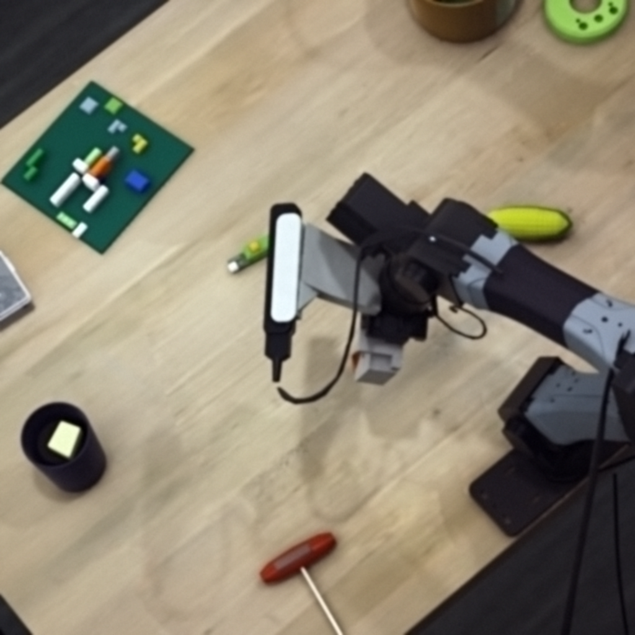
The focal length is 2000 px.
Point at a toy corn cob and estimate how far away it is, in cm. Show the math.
Pixel: (536, 228)
Opposite edges: (529, 206), (529, 239)
Size in the image = 239 - 206 = 33 px
Actual size ≈ 3.5 cm
Depth = focal length × actual size / size in the image = 2000 × 3.5 / 33 = 212.1 cm
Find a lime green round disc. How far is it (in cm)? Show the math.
Pixel: (603, 19)
Opposite edges: (547, 21), (623, 21)
Size in the image = 623 - 547 = 76 px
Actual size ≈ 8.4 cm
Depth = focal length × actual size / size in the image = 2000 × 8.4 / 76 = 221.1 cm
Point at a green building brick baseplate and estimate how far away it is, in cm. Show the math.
Pixel: (66, 181)
Opposite edges: (50, 218), (142, 113)
Size in the image = √((142 - 50)² + (218 - 113)²) = 140 px
Actual size ≈ 16.1 cm
Depth = focal length × actual size / size in the image = 2000 × 16.1 / 140 = 230.0 cm
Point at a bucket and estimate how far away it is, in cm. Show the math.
Pixel: (435, 17)
Opposite edges: (417, 21), (506, 21)
Size in the image = 506 - 417 = 89 px
Actual size ≈ 9.9 cm
Depth = focal length × actual size / size in the image = 2000 × 9.9 / 89 = 222.5 cm
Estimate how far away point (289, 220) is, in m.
1.822
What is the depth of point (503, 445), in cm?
205.1
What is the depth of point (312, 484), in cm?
206.4
